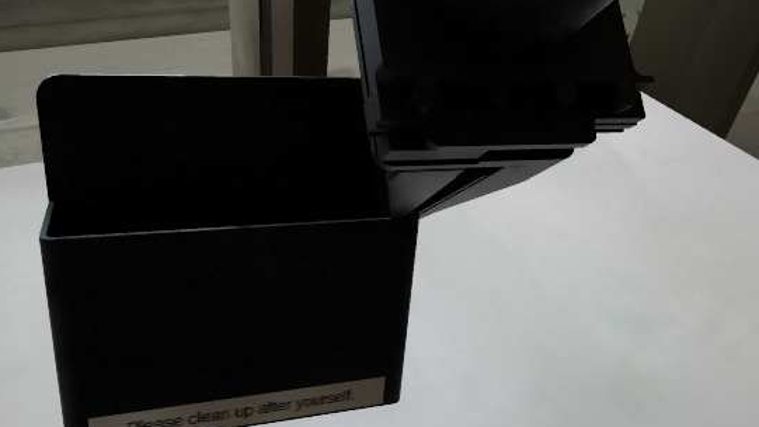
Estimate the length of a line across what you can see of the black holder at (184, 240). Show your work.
Actual span ~ 12.2 cm
Edge pixels: (42, 264), (415, 256)
Span in pixels = sqrt((415 - 42)**2 + (264 - 256)**2) = 373 px
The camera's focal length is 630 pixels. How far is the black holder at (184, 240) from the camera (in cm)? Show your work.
Distance from the camera = focal length * actual span / span in pixels = 630 * 12.2 / 373 = 20.6 cm
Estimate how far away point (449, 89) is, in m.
0.161
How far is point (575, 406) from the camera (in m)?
0.321
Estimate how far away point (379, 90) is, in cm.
15.5
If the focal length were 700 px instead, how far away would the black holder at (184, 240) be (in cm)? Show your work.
Distance from the camera = focal length * actual span / span in pixels = 700 * 12.2 / 373 = 22.9 cm
